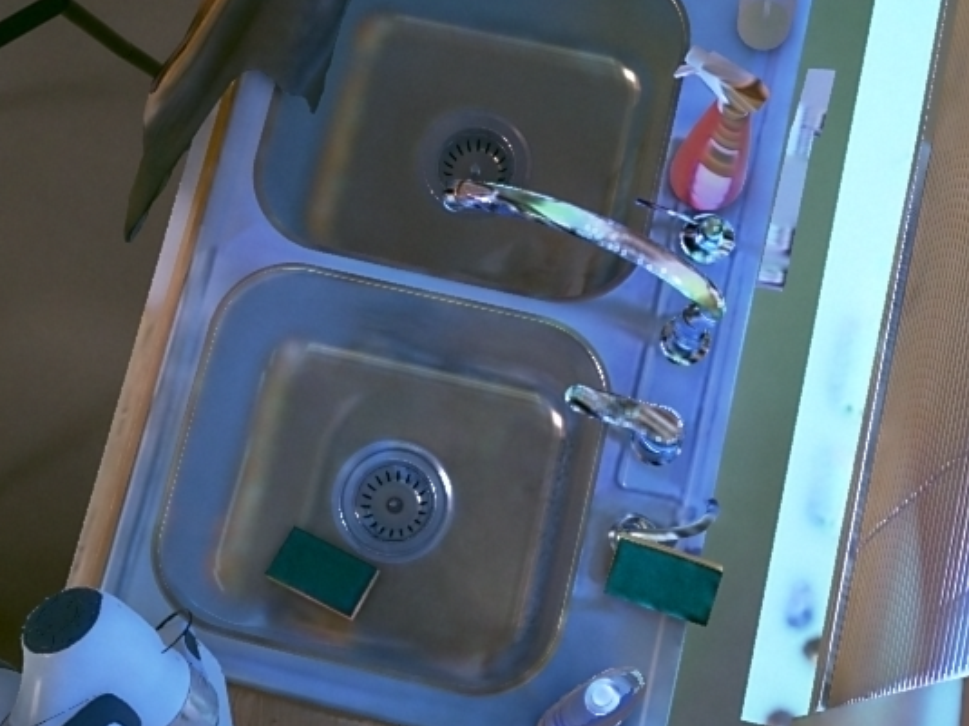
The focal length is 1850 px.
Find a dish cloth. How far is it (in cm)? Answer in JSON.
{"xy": [265, 2], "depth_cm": 189.8}
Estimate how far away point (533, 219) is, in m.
1.552
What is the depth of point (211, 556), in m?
1.943
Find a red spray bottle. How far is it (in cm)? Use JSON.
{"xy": [718, 181], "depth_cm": 175.8}
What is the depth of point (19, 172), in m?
2.968
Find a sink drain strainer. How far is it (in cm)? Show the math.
Pixel: (383, 515)
Opposite edges: (355, 503), (432, 503)
Size in the image = 432 - 355 = 77 px
Real size ≈ 8.3 cm
Depth = focal length × real size / size in the image = 1850 × 8.3 / 77 = 199.4 cm
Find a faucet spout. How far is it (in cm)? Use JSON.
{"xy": [607, 234], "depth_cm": 154.6}
